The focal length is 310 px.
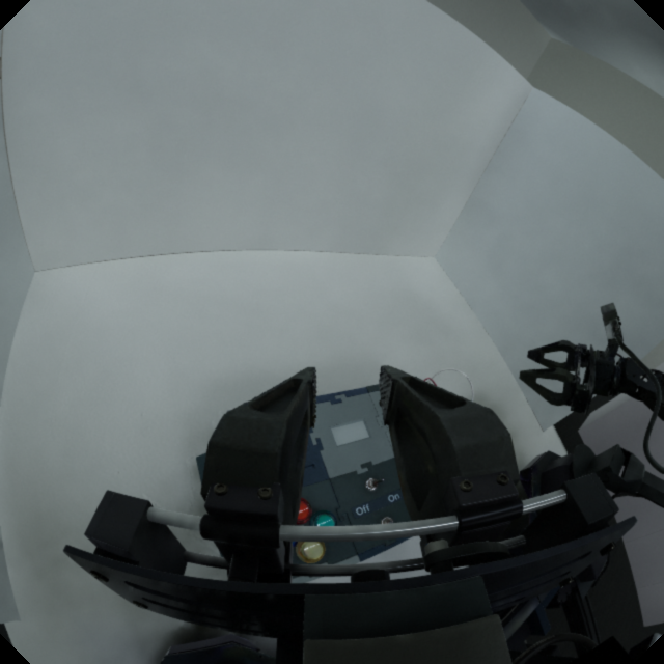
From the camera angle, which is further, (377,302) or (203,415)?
(377,302)

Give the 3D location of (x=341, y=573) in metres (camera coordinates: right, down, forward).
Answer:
(0.003, 0.074, 0.075)

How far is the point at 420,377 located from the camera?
23.57 inches

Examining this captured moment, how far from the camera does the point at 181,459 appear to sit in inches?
14.23

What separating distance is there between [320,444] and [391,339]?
0.326 meters

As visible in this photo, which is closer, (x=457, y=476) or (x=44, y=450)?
(x=457, y=476)

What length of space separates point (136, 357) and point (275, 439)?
45.0 cm

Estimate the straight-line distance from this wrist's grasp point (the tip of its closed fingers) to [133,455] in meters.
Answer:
0.365

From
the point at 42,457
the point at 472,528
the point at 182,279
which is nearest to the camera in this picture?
the point at 472,528

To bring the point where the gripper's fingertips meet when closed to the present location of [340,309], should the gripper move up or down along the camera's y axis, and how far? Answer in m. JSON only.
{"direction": "up", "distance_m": 0.072}

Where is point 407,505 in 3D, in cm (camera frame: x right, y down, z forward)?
(3.0, 6.9, 10.8)

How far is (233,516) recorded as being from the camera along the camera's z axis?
63mm

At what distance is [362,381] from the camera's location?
21.47 inches

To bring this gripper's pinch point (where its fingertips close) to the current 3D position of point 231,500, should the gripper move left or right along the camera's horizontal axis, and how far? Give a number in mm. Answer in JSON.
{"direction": "left", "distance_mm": 33}

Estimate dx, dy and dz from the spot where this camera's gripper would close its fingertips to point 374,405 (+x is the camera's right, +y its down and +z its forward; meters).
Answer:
(0.051, 0.077, 0.280)

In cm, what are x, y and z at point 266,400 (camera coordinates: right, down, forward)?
(-2.4, 2.5, 10.8)

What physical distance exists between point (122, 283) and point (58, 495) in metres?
0.387

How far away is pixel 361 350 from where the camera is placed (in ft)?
1.930

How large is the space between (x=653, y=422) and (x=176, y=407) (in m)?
0.594

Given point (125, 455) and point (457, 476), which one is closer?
point (457, 476)

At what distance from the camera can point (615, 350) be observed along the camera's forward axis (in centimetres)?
30.6

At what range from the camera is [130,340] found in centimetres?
43.1

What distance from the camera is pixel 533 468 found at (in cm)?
41.5

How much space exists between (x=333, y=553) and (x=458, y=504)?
0.303m

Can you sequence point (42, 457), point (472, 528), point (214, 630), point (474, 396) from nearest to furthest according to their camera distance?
point (472, 528) → point (214, 630) → point (42, 457) → point (474, 396)

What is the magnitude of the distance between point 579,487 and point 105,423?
492mm

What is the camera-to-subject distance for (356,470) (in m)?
0.358
